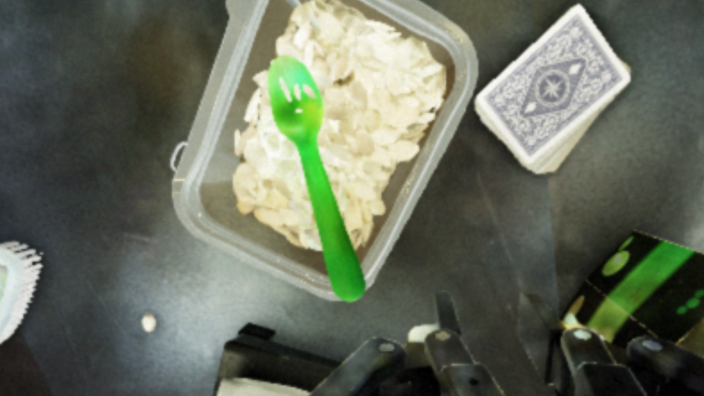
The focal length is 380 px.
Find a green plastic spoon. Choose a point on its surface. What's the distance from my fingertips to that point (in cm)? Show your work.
Where the fingertips would meet: pixel (484, 311), depth: about 16.8 cm
Green plastic spoon: pixel (296, 131), depth: about 24.3 cm
Forward = object depth - fingertip depth = 24.3 - 16.8 = 7.5 cm
Right of the fingertips: about -10.4 cm
Down from the fingertips: about -10.2 cm
Straight-line distance = sqrt(forward^2 + right^2 + down^2) = sqrt(7.5^2 + (-10.4)^2 + (-10.2)^2) = 16.4 cm
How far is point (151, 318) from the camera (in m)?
0.335
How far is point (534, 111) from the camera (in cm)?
26.9
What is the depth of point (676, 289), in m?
0.230
